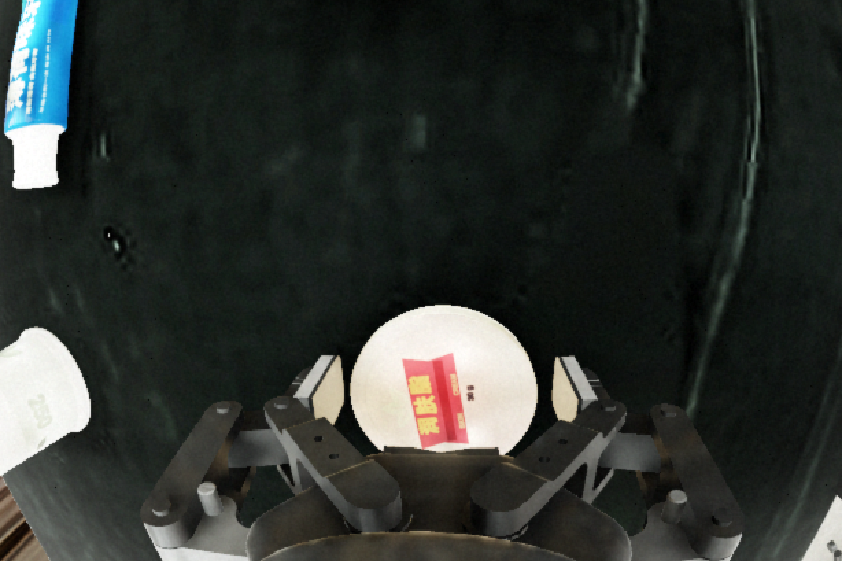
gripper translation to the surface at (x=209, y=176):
10.6 cm to the left, 8.1 cm up and 1.4 cm forward
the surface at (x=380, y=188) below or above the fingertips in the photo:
above
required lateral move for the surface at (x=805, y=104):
right
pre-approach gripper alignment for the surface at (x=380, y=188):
2.7 cm to the left and 7.3 cm up
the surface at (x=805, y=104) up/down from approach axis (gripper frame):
12.1 cm up
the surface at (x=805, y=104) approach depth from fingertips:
1.4 cm
